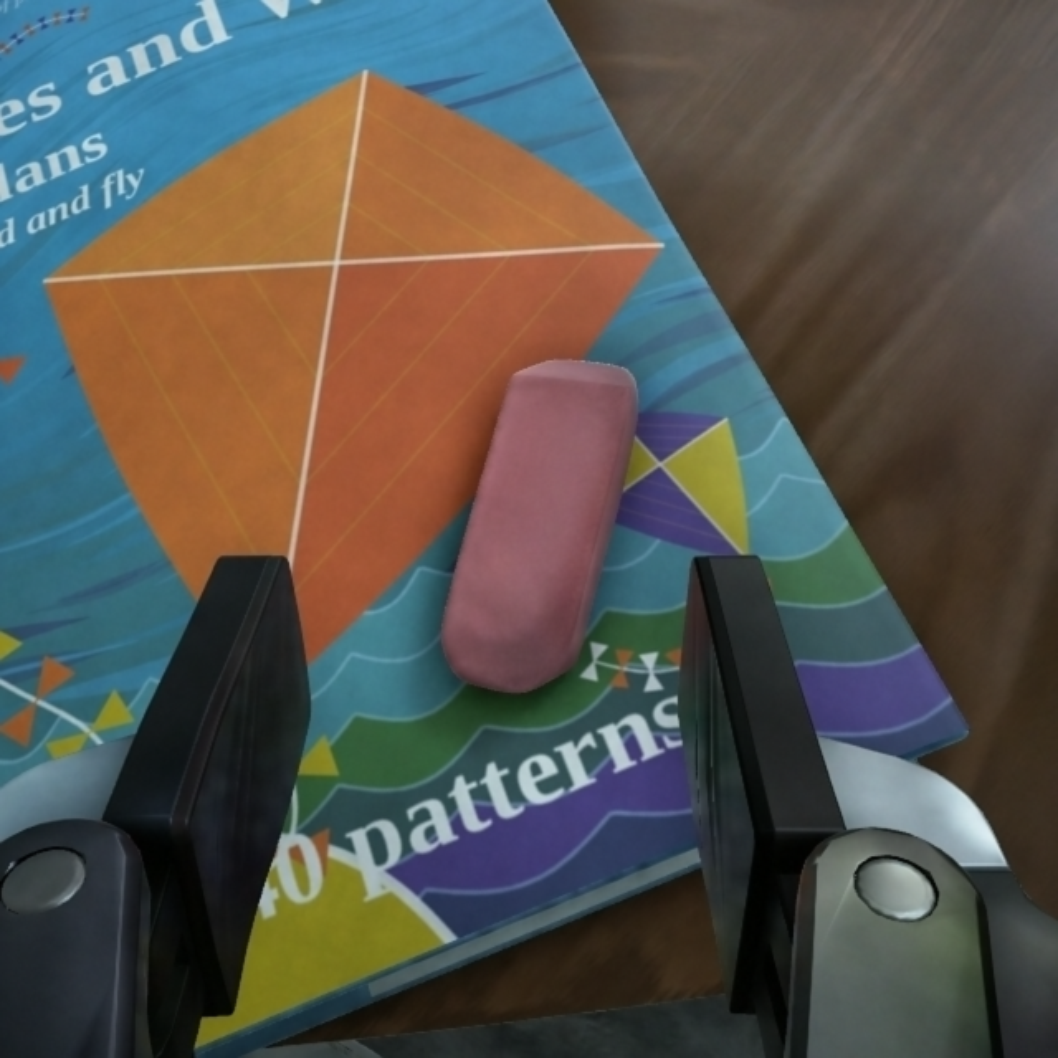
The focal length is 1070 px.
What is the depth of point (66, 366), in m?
0.199
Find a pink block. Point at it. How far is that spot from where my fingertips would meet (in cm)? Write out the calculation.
Where the fingertips would meet: pixel (493, 624), depth ≈ 11.4 cm
Pink block: pixel (514, 595), depth ≈ 15.6 cm
Forward = object depth - fingertip depth = 15.6 - 11.4 = 4.2 cm
Right of the fingertips ≈ 0.2 cm
Down from the fingertips ≈ 0.0 cm
Distance = √(forward² + right² + down²) = √(4.2² + 0.2² + 0.0²) = 4.2 cm
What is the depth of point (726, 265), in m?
0.223
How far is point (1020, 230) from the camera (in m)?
0.216
